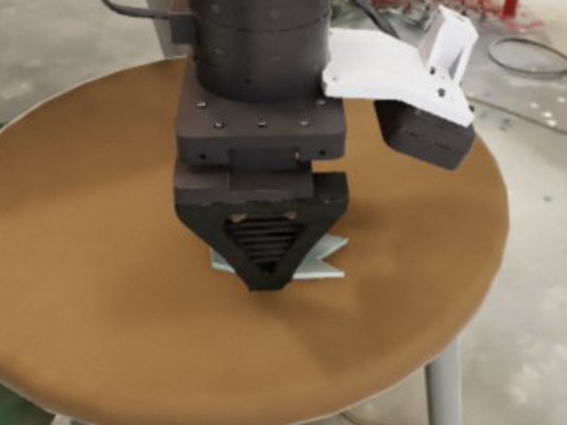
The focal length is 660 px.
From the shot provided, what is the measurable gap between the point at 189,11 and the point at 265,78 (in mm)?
39

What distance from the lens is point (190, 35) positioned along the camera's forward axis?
0.274 meters

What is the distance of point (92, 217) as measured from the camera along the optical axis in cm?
39.3

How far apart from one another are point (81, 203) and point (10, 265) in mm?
49

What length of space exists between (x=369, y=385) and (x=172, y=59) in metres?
0.309

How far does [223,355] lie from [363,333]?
0.206ft

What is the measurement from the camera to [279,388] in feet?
1.005

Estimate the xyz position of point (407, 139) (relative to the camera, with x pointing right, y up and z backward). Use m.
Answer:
(0.055, 0.032, -0.289)

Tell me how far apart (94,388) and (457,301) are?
0.540 feet

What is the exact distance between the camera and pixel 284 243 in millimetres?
311

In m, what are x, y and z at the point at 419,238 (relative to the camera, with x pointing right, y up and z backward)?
(0.076, -0.015, -0.369)

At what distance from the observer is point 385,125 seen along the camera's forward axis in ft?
0.976

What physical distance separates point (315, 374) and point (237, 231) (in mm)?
72

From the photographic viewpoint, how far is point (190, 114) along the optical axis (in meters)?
0.274

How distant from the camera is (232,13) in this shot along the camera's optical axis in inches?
10.01

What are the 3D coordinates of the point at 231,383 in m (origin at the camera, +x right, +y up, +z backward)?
(-0.019, -0.072, -0.310)

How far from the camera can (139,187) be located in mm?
411

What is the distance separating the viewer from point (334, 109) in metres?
0.276
